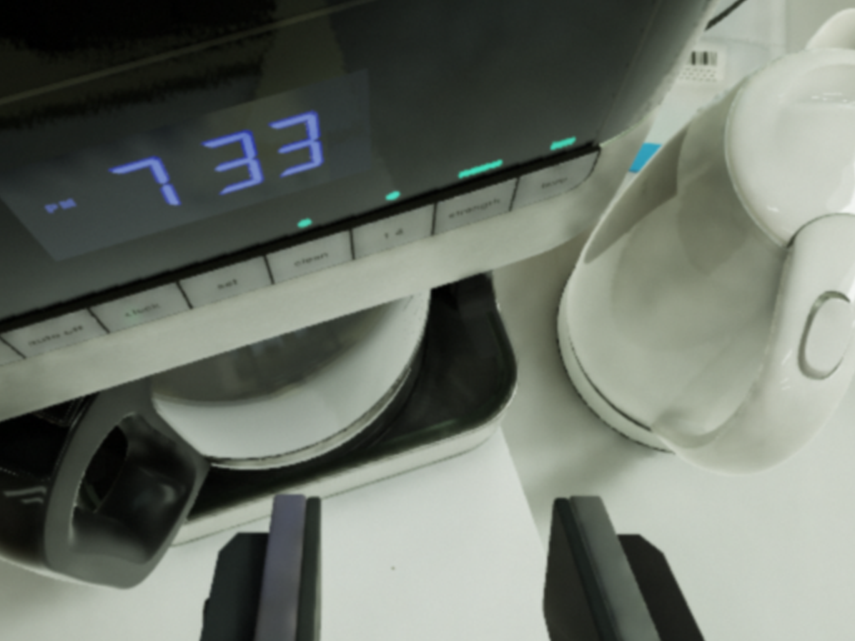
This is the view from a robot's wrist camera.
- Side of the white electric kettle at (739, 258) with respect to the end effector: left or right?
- Confirmed: right.
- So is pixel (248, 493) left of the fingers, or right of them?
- Confirmed: left.
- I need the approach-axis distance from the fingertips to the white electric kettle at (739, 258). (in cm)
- 24.7 centimetres from the fingertips.
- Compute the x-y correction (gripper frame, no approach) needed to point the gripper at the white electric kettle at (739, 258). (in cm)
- You'd move 14.5 centimetres to the right and 2.4 centimetres down.
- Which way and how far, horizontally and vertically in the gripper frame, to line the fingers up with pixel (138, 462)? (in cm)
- Aligning the claw with pixel (138, 462) in the tool frame takes 10.0 centimetres to the left and 8.7 centimetres down.
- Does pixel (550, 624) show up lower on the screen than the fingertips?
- Yes.
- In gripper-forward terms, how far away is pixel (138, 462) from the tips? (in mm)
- Close to 185 millimetres.
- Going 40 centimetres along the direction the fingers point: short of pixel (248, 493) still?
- No.
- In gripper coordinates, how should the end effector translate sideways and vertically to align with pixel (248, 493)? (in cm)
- Aligning the claw with pixel (248, 493) in gripper coordinates takes 6.2 centimetres to the left and 11.5 centimetres down.
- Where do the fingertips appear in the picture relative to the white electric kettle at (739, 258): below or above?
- In the picture, the fingertips are below the white electric kettle at (739, 258).
